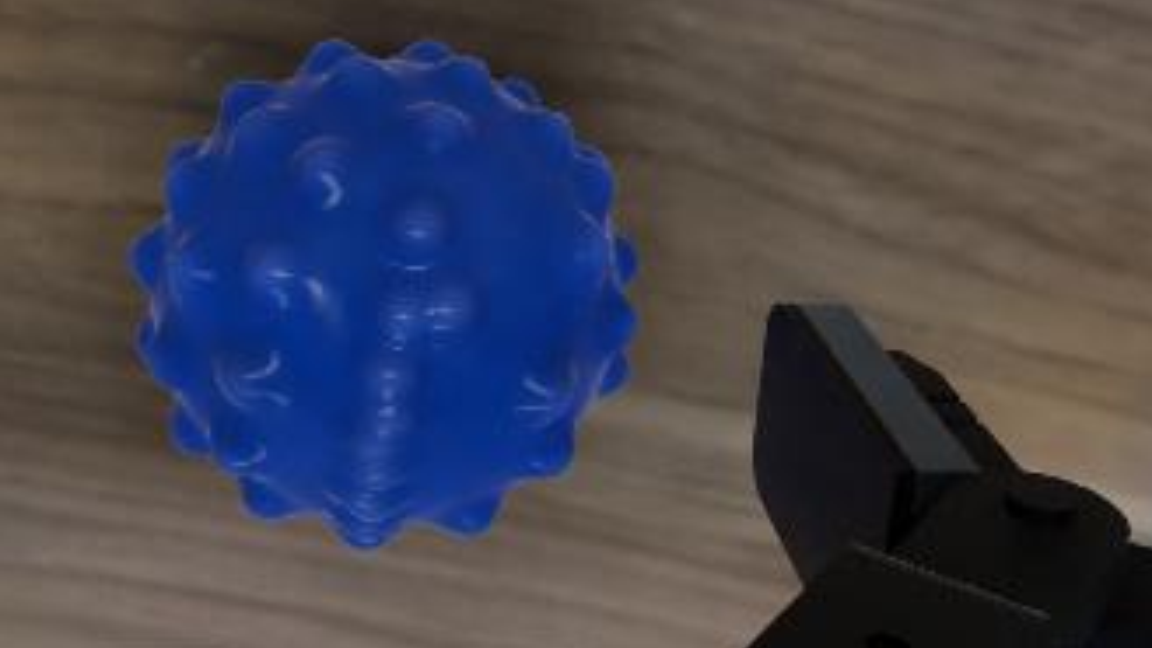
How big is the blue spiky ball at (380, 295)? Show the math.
Real size: about 5.5 cm
Edge pixels: (220, 465), (554, 112)
Apparent size = sqrt((554 - 220)^2 + (465 - 112)^2) = 486 px
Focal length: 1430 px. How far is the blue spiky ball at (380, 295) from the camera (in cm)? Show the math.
Distance from the camera = focal length * real size / apparent size = 1430 * 5.5 / 486 = 16.2 cm
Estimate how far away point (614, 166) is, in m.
0.20
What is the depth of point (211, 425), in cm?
16.1
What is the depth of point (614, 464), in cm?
22.1
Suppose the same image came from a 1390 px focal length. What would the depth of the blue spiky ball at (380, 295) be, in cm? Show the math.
Distance from the camera = focal length * real size / apparent size = 1390 * 5.5 / 486 = 15.7 cm
